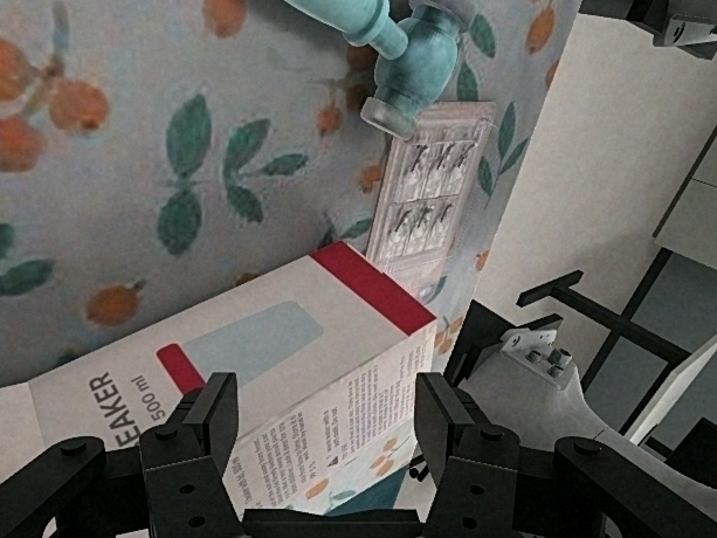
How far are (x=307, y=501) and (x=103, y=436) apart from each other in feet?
1.125

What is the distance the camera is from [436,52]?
0.828 ft

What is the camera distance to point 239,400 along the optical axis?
0.218 m

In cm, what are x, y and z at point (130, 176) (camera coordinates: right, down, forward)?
(-10.4, -4.1, 21.2)

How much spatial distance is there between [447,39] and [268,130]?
0.326 feet

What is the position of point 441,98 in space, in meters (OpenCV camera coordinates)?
(0.051, -0.108, 0.329)

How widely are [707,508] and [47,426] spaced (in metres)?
0.541

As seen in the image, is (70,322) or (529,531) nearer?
(529,531)

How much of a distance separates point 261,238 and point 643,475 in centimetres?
22.4

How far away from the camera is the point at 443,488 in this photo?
8.0 cm

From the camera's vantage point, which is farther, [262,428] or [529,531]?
[262,428]

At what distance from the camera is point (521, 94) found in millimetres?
386

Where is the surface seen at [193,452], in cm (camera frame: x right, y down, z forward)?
(-3.5, 3.9, 9.6)

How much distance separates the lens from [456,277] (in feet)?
1.515

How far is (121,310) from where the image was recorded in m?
0.239

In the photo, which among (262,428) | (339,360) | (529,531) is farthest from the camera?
(339,360)

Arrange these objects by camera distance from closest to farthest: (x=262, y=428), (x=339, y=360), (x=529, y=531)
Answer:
(x=529, y=531)
(x=262, y=428)
(x=339, y=360)

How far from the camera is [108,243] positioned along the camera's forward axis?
219 millimetres

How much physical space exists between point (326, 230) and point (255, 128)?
0.089 metres

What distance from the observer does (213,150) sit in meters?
0.235

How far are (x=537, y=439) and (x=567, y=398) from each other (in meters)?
0.063

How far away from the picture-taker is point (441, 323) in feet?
1.602
